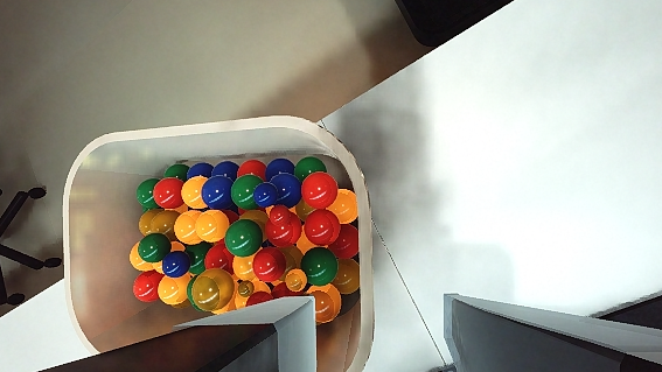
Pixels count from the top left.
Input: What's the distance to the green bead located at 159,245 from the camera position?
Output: 140 mm
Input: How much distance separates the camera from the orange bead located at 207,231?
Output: 126 mm
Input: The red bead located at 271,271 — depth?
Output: 117 mm
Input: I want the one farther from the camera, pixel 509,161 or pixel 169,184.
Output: Pixel 169,184
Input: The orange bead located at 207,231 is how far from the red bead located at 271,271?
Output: 37 mm
